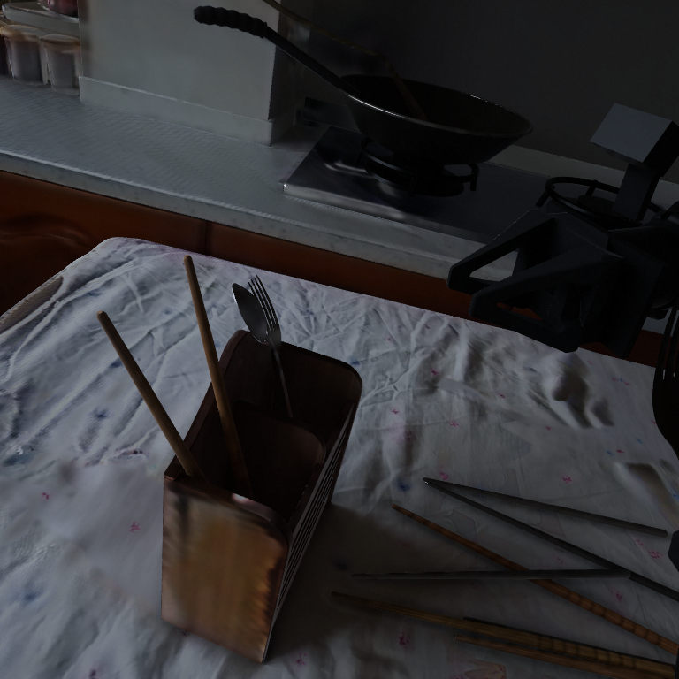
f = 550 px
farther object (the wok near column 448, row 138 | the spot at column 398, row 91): the spot at column 398, row 91
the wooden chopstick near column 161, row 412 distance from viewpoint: 259 millimetres
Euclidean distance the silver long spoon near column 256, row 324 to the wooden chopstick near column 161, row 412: 94 millimetres
